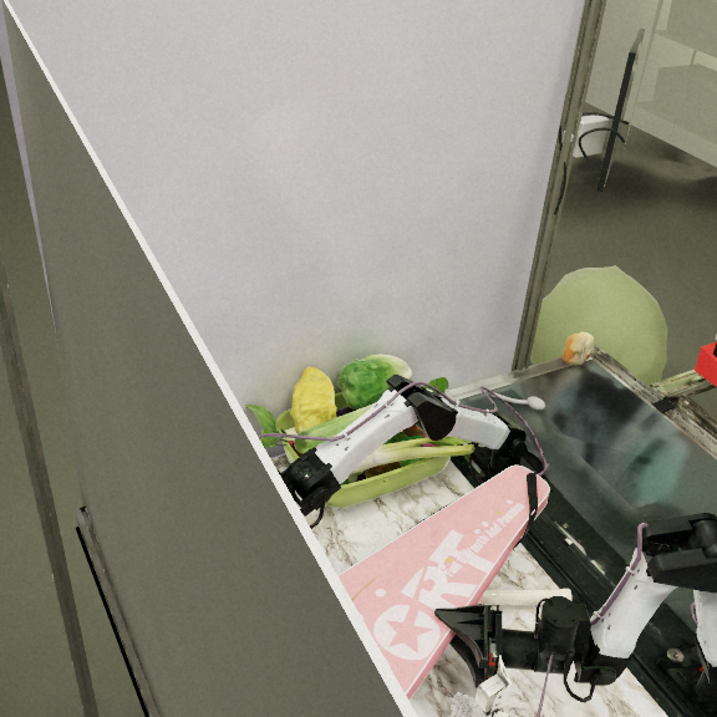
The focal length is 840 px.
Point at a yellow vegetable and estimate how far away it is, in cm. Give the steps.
Pixel: (319, 410)
Opposite edges: (292, 403), (333, 391)
Apparent size = √((333 − 292)² + (403 − 391)²) = 43 px
Physical size ≈ 8.7 cm
Depth = focal length × physical size / apparent size = 840 × 8.7 / 43 = 170.0 cm
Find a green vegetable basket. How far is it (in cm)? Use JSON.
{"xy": [398, 479], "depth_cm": 170.5}
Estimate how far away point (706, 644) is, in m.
1.27
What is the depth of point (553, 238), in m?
1.93
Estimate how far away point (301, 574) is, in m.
0.41
